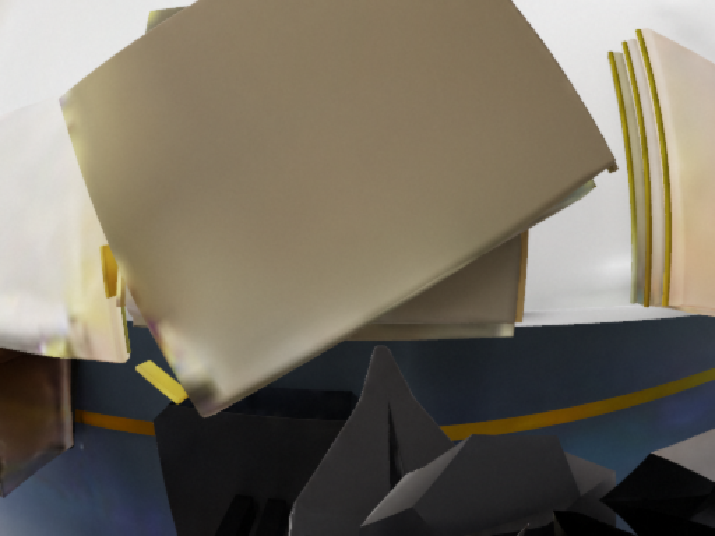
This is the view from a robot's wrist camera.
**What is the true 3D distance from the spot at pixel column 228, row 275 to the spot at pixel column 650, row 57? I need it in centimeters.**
54.2 cm

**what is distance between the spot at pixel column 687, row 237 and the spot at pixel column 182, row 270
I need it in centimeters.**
51.9 cm

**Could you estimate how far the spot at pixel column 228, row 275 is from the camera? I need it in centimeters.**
26.8 cm

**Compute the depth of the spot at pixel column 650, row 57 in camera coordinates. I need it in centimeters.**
31.3 cm

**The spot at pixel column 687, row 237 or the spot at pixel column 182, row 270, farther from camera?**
the spot at pixel column 687, row 237

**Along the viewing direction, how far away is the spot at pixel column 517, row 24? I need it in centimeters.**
26.4 cm

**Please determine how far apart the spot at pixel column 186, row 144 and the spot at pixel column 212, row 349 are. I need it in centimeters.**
16.5 cm

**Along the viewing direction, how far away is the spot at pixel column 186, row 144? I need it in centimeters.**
26.7 cm

